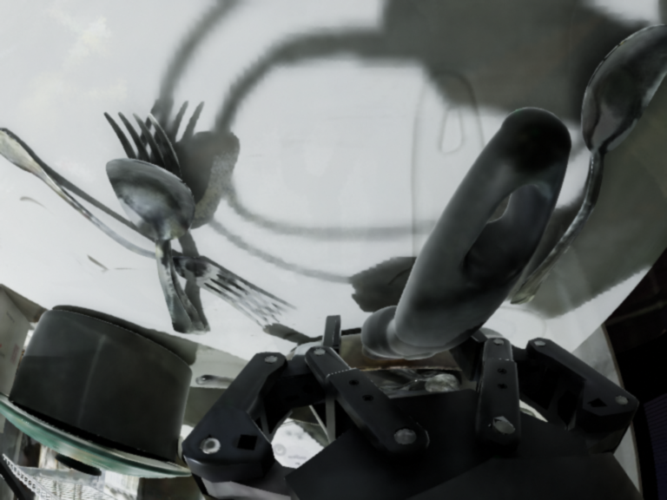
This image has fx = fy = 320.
From where the picture was taken, the large spoon at x=632, y=86 is about 6.7 cm away.
From where the picture was taken, the fork at x=203, y=273 is about 15.9 cm away.
From where the picture was taken, the dark grey pot at x=107, y=373 is about 19.0 cm away.
From where the picture was taken, the spot at x=488, y=356 is about 10.5 cm away.
